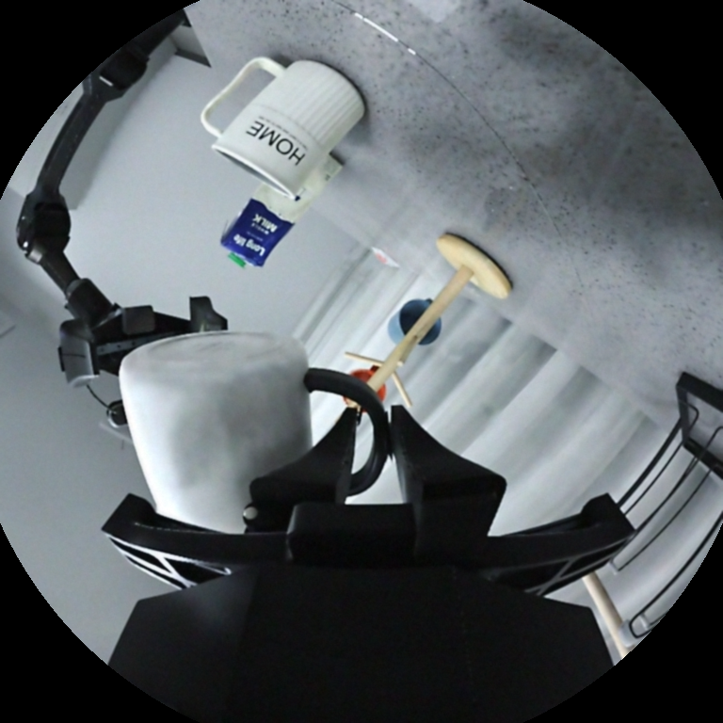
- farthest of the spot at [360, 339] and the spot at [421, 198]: The spot at [360, 339]
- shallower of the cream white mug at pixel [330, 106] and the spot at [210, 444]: The spot at [210, 444]
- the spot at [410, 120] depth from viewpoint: 6 in
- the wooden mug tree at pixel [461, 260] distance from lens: 13 in
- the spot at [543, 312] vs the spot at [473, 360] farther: The spot at [473, 360]
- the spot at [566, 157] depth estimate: 3 in
